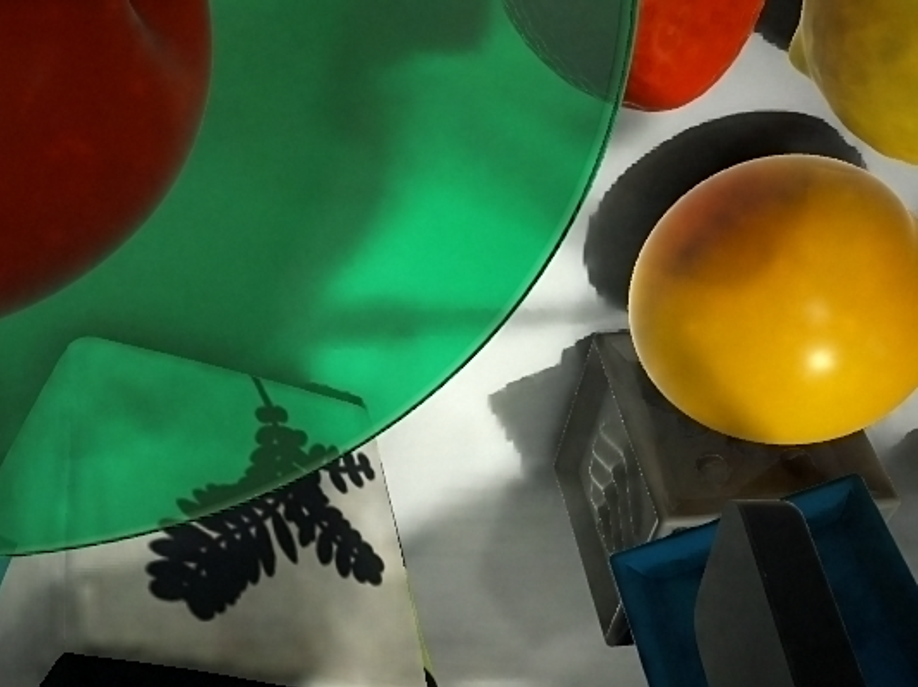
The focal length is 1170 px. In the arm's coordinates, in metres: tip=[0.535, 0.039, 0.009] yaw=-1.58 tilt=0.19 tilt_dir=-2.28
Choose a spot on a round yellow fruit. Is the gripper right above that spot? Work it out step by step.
Round yellow fruit: pixel (820, 334)
Spot straight below the gripper: (259, 84)
Offset right in the picture ≈ 0.094 m
Offset up in the picture ≈ -0.046 m
Picture right, in the arm's axes = (cos(yaw), sin(yaw)) = (cos(-1.58), sin(-1.58)) = (-0.009, -1.000)
Picture up, in the arm's axes = (-sin(yaw), cos(yaw)) = (1.000, -0.009)
Move = offset right × picture right + offset up × picture up = 0.094 × (-0.009, -1.000) + (-0.046) × (1.000, -0.009) = (-0.047, -0.094) m
Goal = tip + move = (0.535, 0.039) + (-0.047, -0.094) = (0.488, -0.055) m
Length of the move = √((-0.047)² + (-0.094)²) = 0.105 m
Lined up (within 0.02 m)? 0.105 ≥ 0.02, so no
